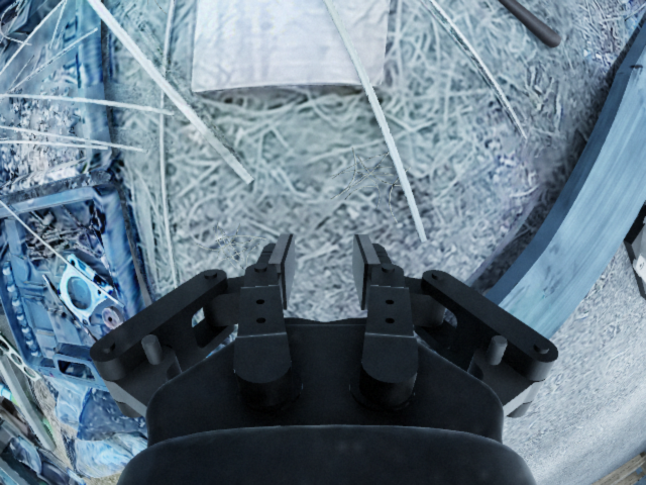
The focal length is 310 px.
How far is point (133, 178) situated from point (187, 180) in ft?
0.26

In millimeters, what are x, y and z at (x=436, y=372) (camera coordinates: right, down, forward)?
(27, 31, 67)

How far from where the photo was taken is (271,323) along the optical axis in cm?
7.6

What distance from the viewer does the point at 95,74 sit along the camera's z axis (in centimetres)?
24.1

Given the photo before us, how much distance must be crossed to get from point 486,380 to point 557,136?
0.39 metres

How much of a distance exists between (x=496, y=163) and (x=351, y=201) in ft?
0.59

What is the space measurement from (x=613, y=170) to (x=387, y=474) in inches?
16.77

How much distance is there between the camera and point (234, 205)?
0.33 meters

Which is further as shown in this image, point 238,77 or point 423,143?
point 423,143

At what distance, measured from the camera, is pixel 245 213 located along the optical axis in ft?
1.10

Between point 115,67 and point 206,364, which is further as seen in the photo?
point 115,67

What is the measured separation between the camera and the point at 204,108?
0.30m

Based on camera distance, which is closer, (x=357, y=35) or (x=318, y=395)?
(x=318, y=395)

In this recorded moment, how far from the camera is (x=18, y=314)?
33.5 cm

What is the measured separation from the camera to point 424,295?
107mm

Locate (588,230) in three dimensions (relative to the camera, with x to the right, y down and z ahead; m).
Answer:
(0.318, -0.014, 0.276)

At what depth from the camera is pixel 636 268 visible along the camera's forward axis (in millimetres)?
350
